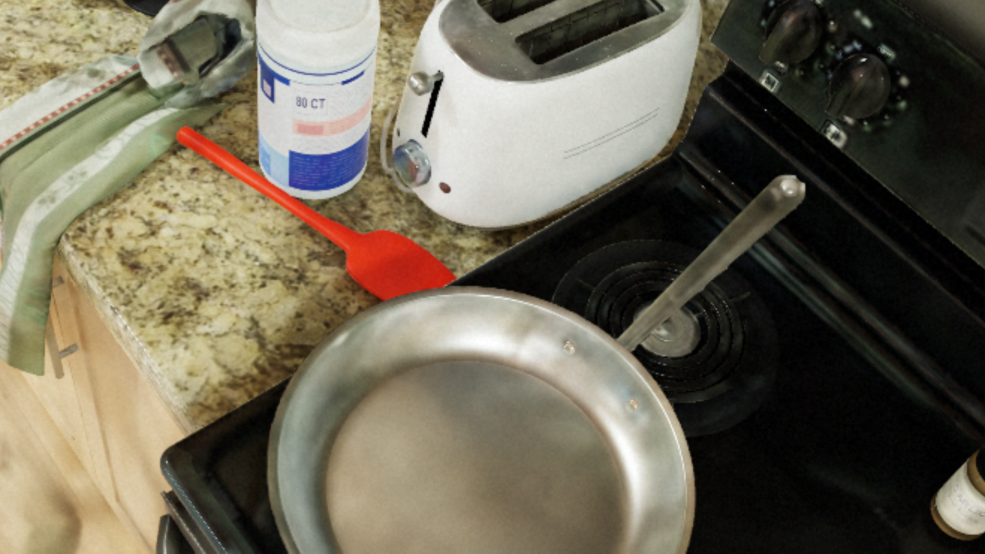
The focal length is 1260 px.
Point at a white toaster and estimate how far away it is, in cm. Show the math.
Pixel: (517, 147)
Opposite edges: (393, 153), (701, 9)
Span in the image = √((701 − 393)² + (153 − 9)²) = 340 px
Physical span ≈ 30.8 cm
Depth = focal length × physical span / span in the image = 1260 × 30.8 / 340 = 114.1 cm
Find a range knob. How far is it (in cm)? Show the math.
Pixel: (861, 96)
Opposite edges: (858, 53), (858, 118)
Span in the image = 118 − 53 = 65 px
Physical span ≈ 5.0 cm
Depth = focal length × physical span / span in the image = 1260 × 5.0 / 65 = 96.9 cm
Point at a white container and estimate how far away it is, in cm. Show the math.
Pixel: (322, 11)
Opposite edges: (257, 80), (373, 80)
Span in the image = 373 − 257 = 116 px
Physical span ≈ 10.4 cm
Depth = focal length × physical span / span in the image = 1260 × 10.4 / 116 = 113.0 cm
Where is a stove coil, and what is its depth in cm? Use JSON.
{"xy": [681, 333], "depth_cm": 107.1}
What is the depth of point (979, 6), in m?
0.942
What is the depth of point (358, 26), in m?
1.062
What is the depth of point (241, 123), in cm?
126.7
